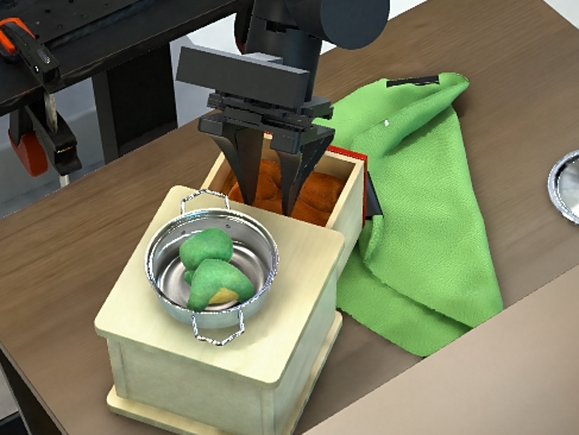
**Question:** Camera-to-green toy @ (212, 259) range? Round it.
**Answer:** Approximately 1.2 m.

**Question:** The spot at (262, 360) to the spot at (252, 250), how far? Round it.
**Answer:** Approximately 0.1 m.

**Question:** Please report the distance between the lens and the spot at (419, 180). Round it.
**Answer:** Approximately 1.4 m.

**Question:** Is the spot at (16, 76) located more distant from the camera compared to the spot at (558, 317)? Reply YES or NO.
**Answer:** YES.

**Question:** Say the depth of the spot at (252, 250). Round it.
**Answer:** Approximately 1.2 m.

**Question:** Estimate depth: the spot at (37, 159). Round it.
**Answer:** Approximately 1.6 m.

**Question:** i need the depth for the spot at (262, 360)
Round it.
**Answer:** Approximately 1.2 m.

